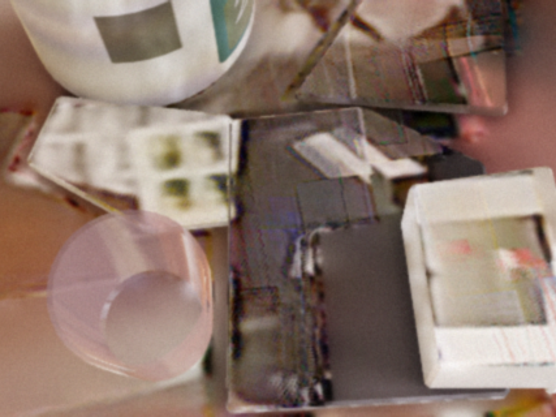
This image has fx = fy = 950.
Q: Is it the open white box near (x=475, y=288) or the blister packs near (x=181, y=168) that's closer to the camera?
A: the open white box
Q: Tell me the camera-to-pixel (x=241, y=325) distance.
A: about 46.1cm
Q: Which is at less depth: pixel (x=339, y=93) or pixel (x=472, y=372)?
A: pixel (x=472, y=372)
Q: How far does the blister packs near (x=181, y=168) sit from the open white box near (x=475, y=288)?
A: about 16.8cm
